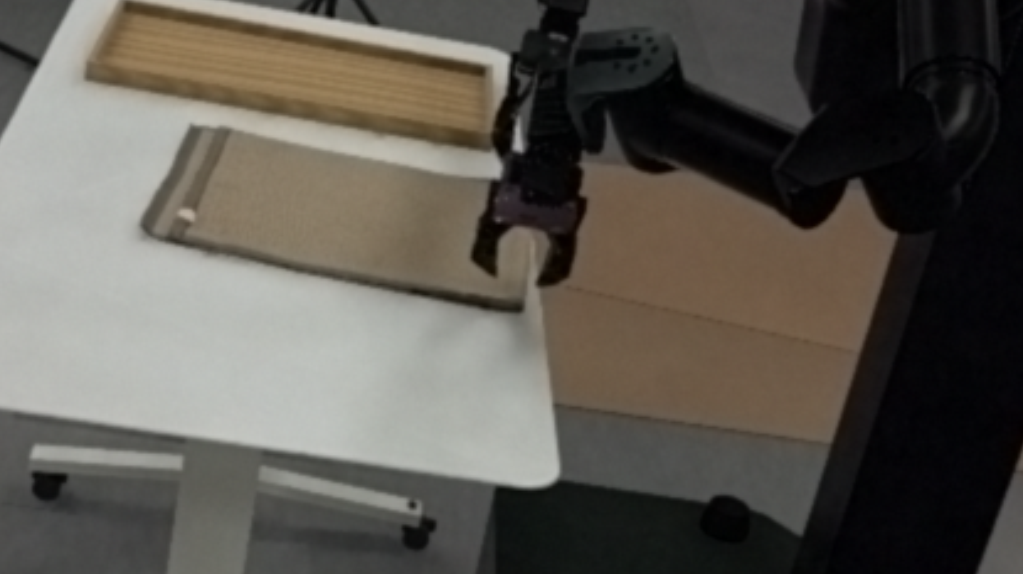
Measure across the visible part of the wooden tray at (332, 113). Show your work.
True span ≈ 49.1 cm
Endpoints: (86, 69), (487, 141)
Apparent span = sqrt((487 - 86)^2 + (141 - 69)^2) = 407 px
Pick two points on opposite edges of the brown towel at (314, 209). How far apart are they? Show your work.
True span ≈ 40.7 cm
Endpoints: (165, 179), (529, 253)
Apparent span = sqrt((529 - 165)^2 + (253 - 179)^2) = 371 px
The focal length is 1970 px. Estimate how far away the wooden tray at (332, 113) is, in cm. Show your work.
Depth = focal length * true span / apparent span = 1970 * 49.1 / 407 = 237.7 cm
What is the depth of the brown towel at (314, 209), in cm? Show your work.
Depth = focal length * true span / apparent span = 1970 * 40.7 / 371 = 216.1 cm
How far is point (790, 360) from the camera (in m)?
3.87
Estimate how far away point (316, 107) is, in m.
2.39
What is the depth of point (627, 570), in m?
2.52
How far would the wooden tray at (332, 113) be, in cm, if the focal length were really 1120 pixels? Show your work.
Depth = focal length * true span / apparent span = 1120 * 49.1 / 407 = 135.1 cm
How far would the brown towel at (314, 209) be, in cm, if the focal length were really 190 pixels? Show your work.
Depth = focal length * true span / apparent span = 190 * 40.7 / 371 = 20.8 cm
